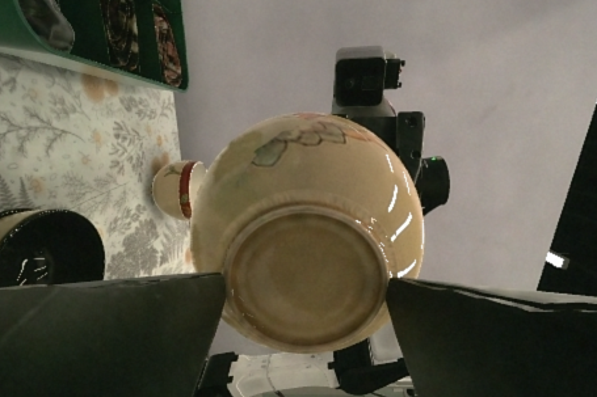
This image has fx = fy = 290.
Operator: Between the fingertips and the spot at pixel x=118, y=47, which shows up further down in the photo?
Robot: the fingertips
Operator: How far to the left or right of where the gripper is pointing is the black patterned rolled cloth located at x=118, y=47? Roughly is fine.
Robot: 23 centimetres to the left
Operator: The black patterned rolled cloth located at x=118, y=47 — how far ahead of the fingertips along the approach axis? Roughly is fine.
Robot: about 34 centimetres
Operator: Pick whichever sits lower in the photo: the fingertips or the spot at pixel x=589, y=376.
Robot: the spot at pixel x=589, y=376
